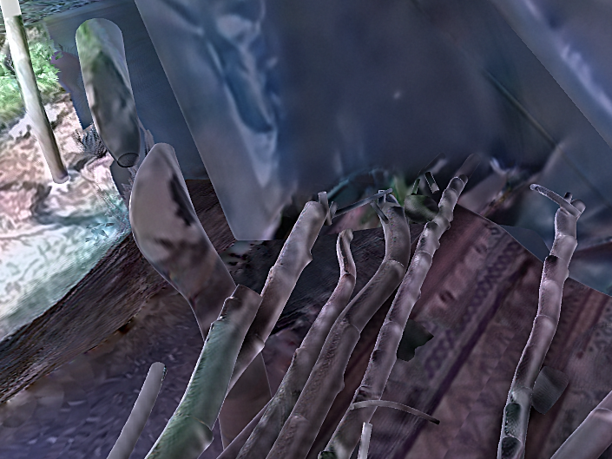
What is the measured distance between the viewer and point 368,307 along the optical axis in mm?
497

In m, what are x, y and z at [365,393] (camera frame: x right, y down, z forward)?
(0.040, 0.111, 0.424)

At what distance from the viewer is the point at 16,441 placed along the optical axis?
1486 millimetres

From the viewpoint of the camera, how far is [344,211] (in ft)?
1.87

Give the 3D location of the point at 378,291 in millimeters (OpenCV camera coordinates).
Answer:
(60, 51, 511)

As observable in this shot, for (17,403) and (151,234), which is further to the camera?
(17,403)

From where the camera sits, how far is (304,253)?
0.49 meters

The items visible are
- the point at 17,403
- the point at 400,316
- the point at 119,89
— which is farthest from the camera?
the point at 17,403

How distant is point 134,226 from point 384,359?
376mm

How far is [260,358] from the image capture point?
63.1 centimetres

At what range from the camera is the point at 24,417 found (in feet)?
5.07

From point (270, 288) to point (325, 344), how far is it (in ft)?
0.19

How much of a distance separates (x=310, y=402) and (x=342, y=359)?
1.86 inches

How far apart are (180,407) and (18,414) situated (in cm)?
139.9

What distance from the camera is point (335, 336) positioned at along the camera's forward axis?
1.527 feet

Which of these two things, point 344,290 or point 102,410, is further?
point 102,410

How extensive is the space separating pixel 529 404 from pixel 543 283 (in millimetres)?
131

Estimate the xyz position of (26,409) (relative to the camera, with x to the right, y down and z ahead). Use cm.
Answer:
(-70.6, 45.5, 156.7)

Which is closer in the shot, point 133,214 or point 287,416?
point 287,416

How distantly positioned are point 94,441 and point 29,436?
168 mm

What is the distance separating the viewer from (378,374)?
44.0cm

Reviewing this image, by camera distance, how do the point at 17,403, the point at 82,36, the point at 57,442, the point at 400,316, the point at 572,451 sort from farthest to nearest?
the point at 17,403, the point at 57,442, the point at 82,36, the point at 400,316, the point at 572,451

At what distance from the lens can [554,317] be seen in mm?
499
